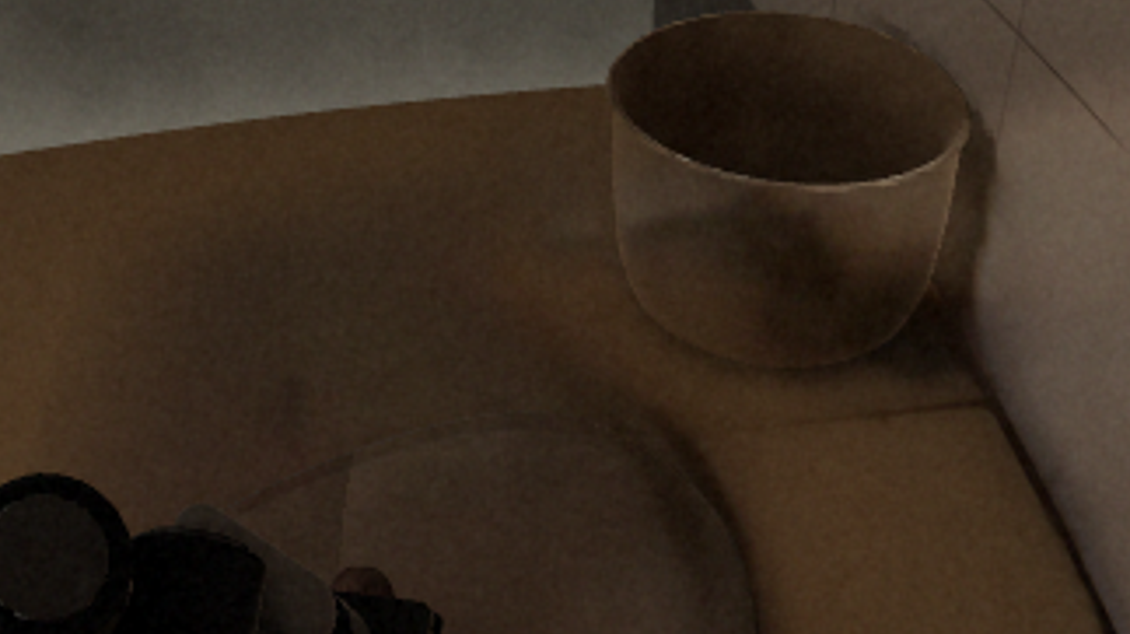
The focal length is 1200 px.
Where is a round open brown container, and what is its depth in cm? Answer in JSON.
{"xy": [802, 190], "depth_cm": 87.9}
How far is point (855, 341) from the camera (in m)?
0.99
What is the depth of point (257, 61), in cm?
230.6
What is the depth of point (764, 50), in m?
1.12
